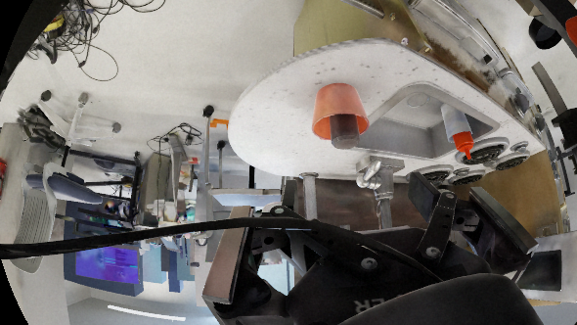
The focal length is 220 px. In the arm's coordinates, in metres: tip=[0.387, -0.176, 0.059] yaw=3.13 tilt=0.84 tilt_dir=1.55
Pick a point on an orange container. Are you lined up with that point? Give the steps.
Orange container: pixel (325, 107)
Going straight down, the gripper lands at: (339, 77)
Gap right in the picture: about -0.016 m
Gap up in the picture: about -0.007 m
Picture right, in the arm's axes = (cos(yaw), sin(yaw)) = (cos(3.13), sin(3.13)) = (-1.000, 0.012)
Picture up, in the arm's axes = (-sin(yaw), cos(yaw)) = (-0.012, -1.000)
Move = gap right * picture right + gap up * picture up = -0.016 * (-1.000, 0.012) + (-0.007) * (-0.012, -1.000) = (0.016, 0.007) m
Goal = tip + move = (0.387, -0.176) + (0.016, 0.007) = (0.403, -0.169) m
Length of the move = sqrt(0.016^2 + 0.007^2) = 0.017 m
Lined up (within 0.02 m)? 0.017 < 0.02, so yes
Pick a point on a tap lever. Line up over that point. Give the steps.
Tap lever: pixel (368, 182)
Going straight down, the gripper lands at: (339, 77)
Gap right in the picture: about 0.070 m
Gap up in the picture: about -0.226 m
Picture right, in the arm's axes = (cos(yaw), sin(yaw)) = (cos(3.13), sin(3.13)) = (-1.000, 0.012)
Picture up, in the arm's axes = (-sin(yaw), cos(yaw)) = (-0.012, -1.000)
Move = gap right * picture right + gap up * picture up = 0.070 * (-1.000, 0.012) + (-0.226) * (-0.012, -1.000) = (-0.067, 0.227) m
Goal = tip + move = (0.387, -0.176) + (-0.067, 0.227) = (0.320, 0.051) m
Length of the move = sqrt((-0.067)^2 + 0.227^2) = 0.237 m
Lined up to begin with (within 0.02 m)? 0.237 >= 0.02, so no
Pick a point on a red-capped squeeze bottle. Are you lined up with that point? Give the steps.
Red-capped squeeze bottle: pixel (466, 138)
Going straight down, the gripper lands at: (339, 77)
Gap right in the picture: about 0.223 m
Gap up in the picture: about -0.117 m
Picture right, in the arm's axes = (cos(yaw), sin(yaw)) = (cos(3.13), sin(3.13)) = (-1.000, 0.012)
Picture up, in the arm's axes = (-sin(yaw), cos(yaw)) = (-0.012, -1.000)
Move = gap right * picture right + gap up * picture up = 0.223 * (-1.000, 0.012) + (-0.117) * (-0.012, -1.000) = (-0.222, 0.120) m
Goal = tip + move = (0.387, -0.176) + (-0.222, 0.120) = (0.165, -0.056) m
Length of the move = sqrt((-0.222)^2 + 0.120^2) = 0.252 m
Lined up (within 0.02 m)? 0.252 >= 0.02, so no
